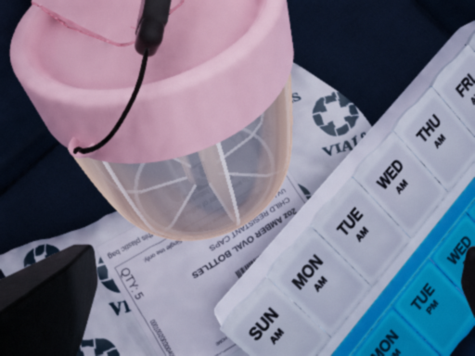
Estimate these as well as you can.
Measured along the approach axis, the fingertips are short of the spot at pixel 228,25 by 6.0 cm.
Measured along the approach axis, the fingertips are short of the spot at pixel 273,22 by 5.0 cm.
Measured along the approach axis, the fingertips are short of the spot at pixel 101,12 by 7.6 cm.
Lining up the fingers on the spot at pixel 101,12 means moving them 5.5 cm to the left and 5.2 cm up.
Viewed through the wrist-mounted camera, the spot at pixel 273,22 is displaced vertically from the gripper's boresight by 5.0 cm up.
The side of the gripper that the spot at pixel 228,25 is on is the left.
As shown by the wrist cam, the gripper reaches the spot at pixel 228,25 in aim by moving up.
